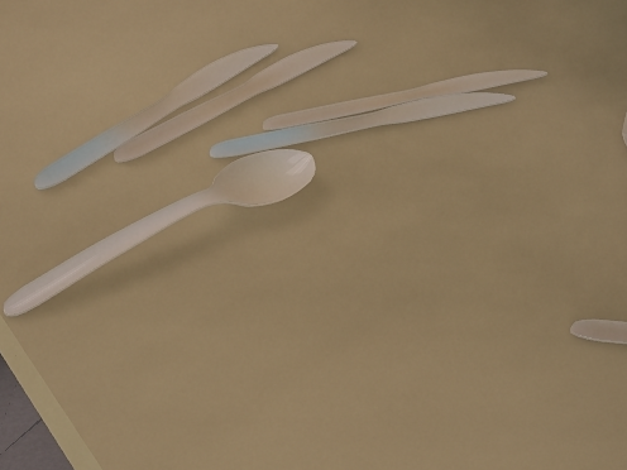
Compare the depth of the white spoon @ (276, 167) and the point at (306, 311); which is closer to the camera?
the point at (306, 311)
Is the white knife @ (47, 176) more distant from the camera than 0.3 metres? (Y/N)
Y
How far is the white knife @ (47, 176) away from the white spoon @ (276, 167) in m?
0.095 metres
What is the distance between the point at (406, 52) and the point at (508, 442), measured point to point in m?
0.263 metres
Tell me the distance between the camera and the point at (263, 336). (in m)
0.343 metres
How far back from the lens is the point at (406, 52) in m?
0.521 metres
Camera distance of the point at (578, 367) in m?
0.351 metres
